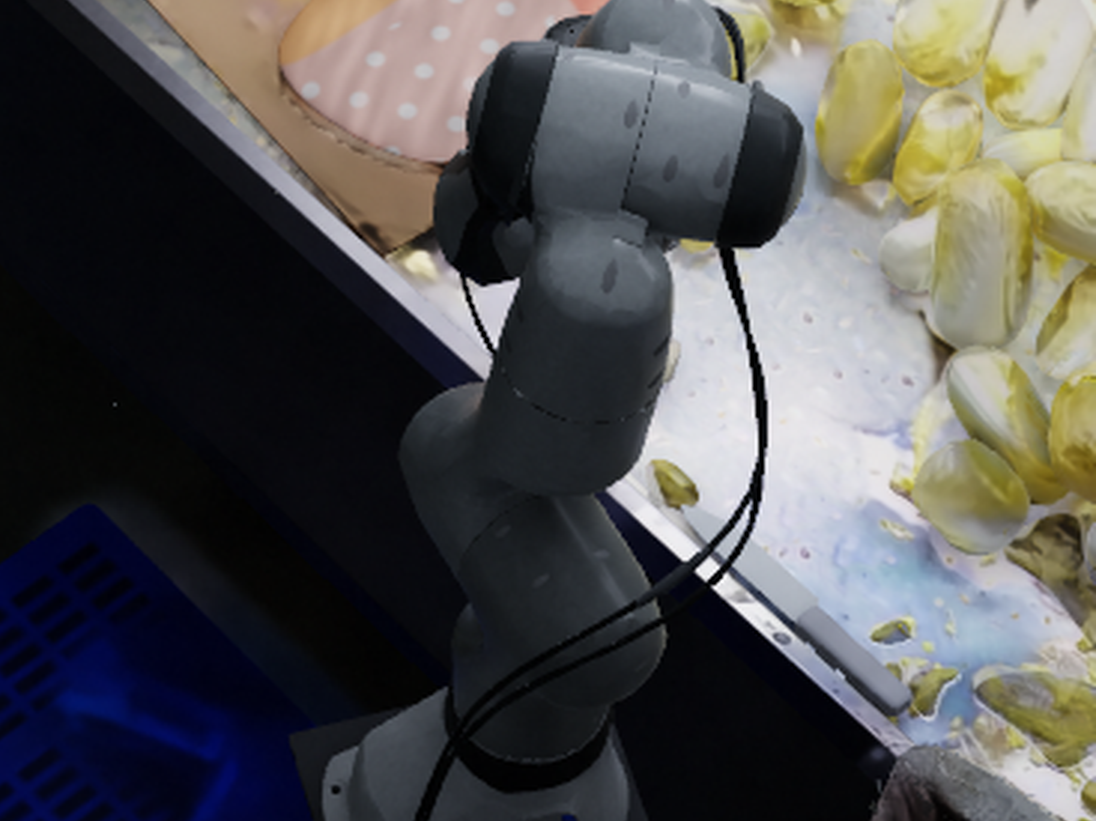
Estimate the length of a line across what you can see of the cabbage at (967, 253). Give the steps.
True span: about 7.7 cm
Edge pixels: (932, 253), (1033, 253)
Span in pixels = 1033 - 932 = 101 px
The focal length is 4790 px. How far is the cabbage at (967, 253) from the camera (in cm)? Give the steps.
Distance from the camera = focal length * true span / span in pixels = 4790 * 7.7 / 101 = 365.2 cm
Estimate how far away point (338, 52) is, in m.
3.952
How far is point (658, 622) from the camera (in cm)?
307.0
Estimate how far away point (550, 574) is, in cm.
318.1
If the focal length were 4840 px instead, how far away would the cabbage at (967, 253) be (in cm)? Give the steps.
Distance from the camera = focal length * true span / span in pixels = 4840 * 7.7 / 101 = 369.0 cm
